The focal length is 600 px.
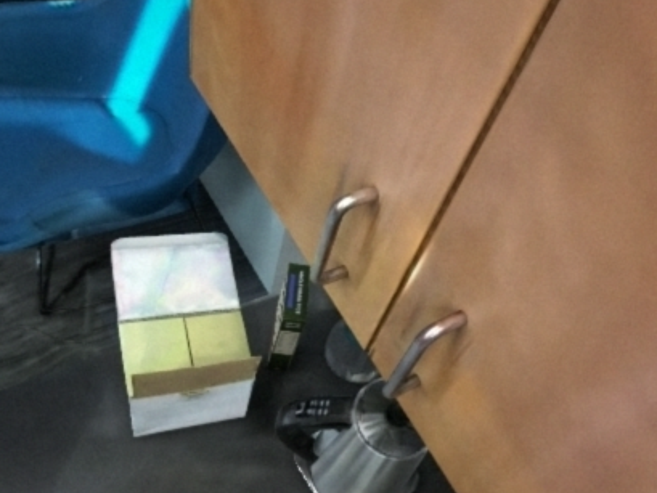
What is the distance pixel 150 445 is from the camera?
0.938 meters

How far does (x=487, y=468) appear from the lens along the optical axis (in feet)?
1.318

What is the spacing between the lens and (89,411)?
0.955 meters

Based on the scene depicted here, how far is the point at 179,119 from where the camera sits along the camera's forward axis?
6.427 feet

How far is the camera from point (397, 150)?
38.4 cm

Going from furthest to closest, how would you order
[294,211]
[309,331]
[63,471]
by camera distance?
[309,331] > [63,471] > [294,211]

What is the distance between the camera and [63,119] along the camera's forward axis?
194.2cm

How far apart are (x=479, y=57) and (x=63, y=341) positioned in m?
1.850

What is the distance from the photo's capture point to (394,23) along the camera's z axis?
351mm

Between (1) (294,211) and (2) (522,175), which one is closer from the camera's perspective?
(2) (522,175)

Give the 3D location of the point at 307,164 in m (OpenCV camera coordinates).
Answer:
(-0.010, -0.062, 0.500)

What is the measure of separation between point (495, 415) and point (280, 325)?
0.569m

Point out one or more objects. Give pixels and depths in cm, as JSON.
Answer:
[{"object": "silver electric kettle", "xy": [379, 455], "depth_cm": 73.8}, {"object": "white cardboard box", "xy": [188, 320], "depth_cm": 89.0}]

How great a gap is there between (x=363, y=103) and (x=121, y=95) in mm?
1790

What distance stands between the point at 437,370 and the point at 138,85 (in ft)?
5.922

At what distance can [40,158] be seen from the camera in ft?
6.058

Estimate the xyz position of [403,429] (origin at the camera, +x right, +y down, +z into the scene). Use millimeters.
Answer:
(102, 238, 756)
